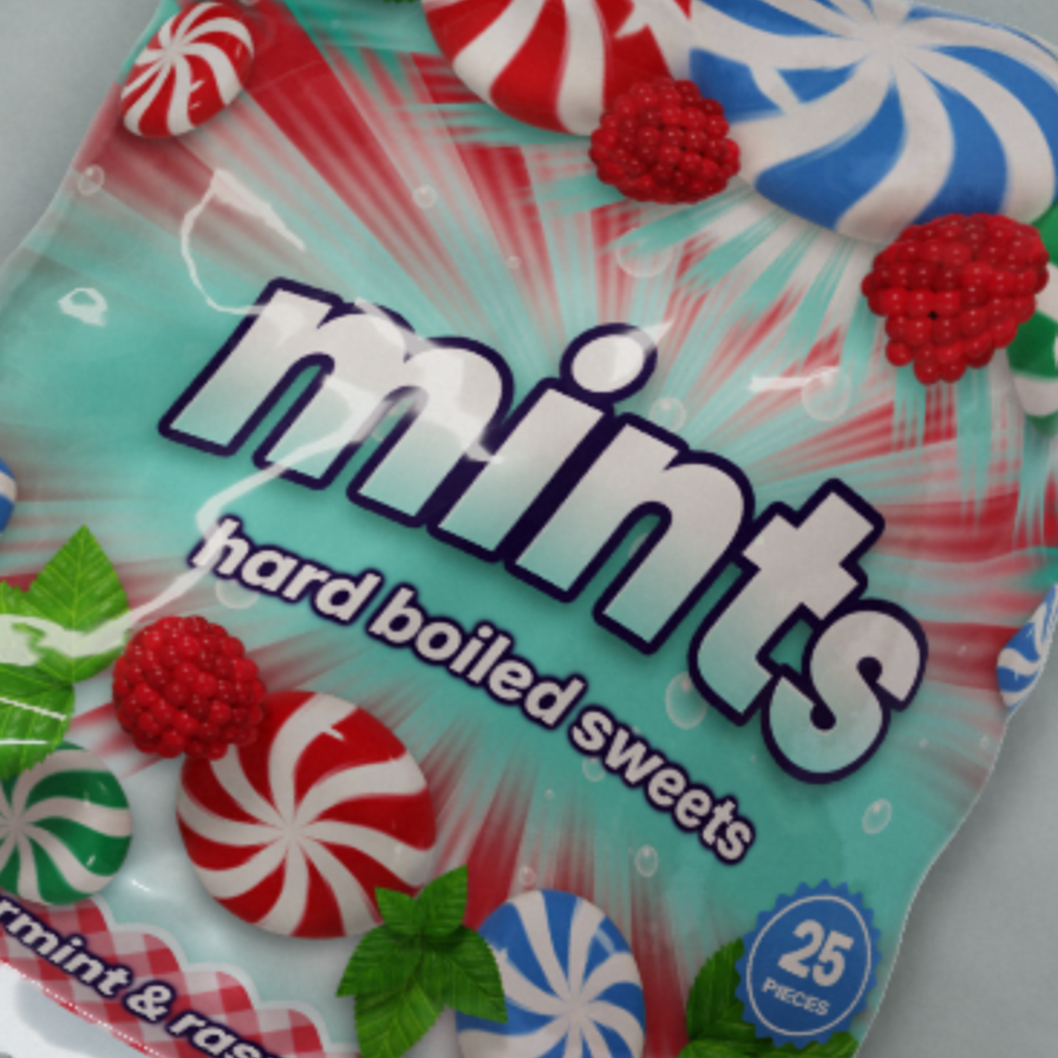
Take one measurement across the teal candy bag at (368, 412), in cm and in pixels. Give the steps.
Actual span ≈ 12.3 cm
Opposite edges: (26, 238), (1002, 736)
Span in the image = √((1002 − 26)² + (736 − 238)²) = 1096 px
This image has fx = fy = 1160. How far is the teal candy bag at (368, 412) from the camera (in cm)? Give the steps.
Depth = focal length × actual span / span in the image = 1160 × 12.3 / 1096 = 13.0 cm
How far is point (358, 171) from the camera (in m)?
0.12
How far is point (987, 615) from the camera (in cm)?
13.0
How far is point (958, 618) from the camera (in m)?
0.13
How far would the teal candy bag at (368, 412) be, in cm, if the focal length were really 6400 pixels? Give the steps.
Depth = focal length × actual span / span in the image = 6400 × 12.3 / 1096 = 71.8 cm
